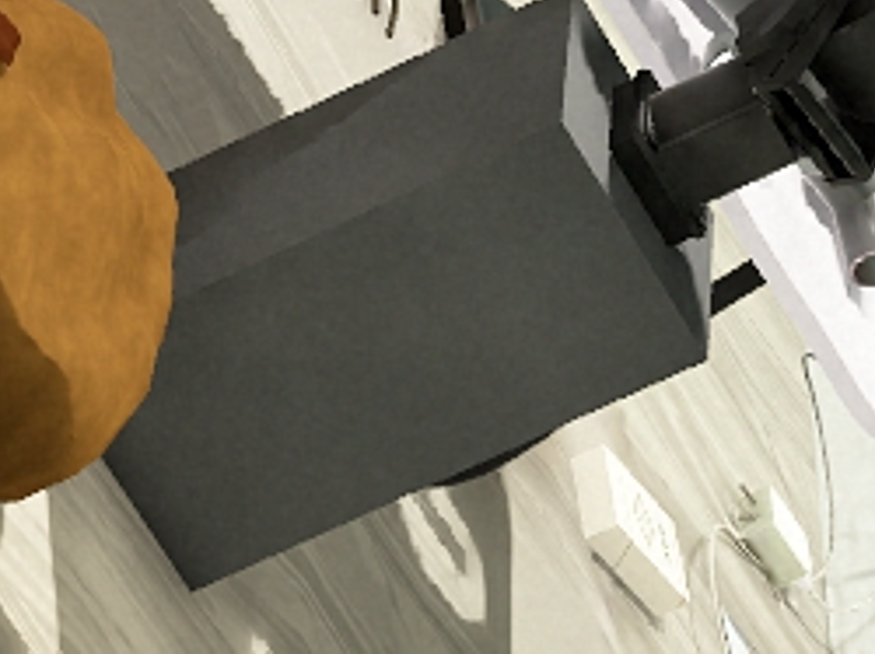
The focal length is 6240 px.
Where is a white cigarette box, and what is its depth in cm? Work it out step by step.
Position in the image: (628, 526)
Opposite edges: (570, 464), (689, 598)
Size in the image = √((689 − 570)² + (598 − 464)²) = 179 px
True size ≈ 10.7 cm
Distance = focal length × true size / size in the image = 6240 × 10.7 / 179 = 373.0 cm
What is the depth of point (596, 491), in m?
3.57
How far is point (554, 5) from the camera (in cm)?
292.0
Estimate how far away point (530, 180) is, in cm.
282.1
